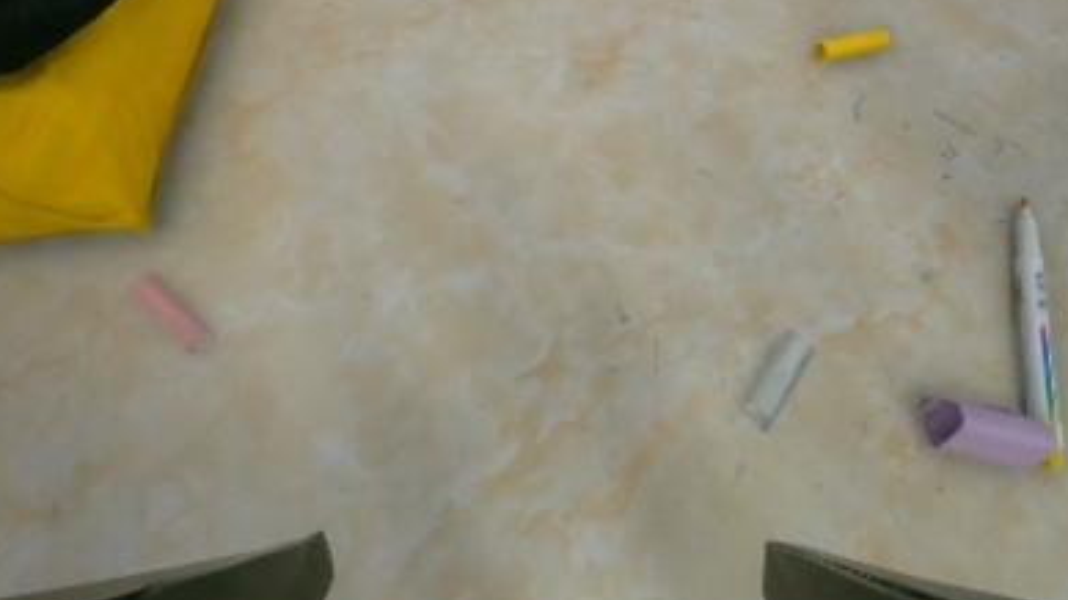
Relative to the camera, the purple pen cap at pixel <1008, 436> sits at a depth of 21.6 centimetres.
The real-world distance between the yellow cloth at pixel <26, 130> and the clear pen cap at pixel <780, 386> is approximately 31.8 centimetres.
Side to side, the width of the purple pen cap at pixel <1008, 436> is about 2.4 centimetres.
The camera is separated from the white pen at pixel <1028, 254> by 26.6 centimetres.
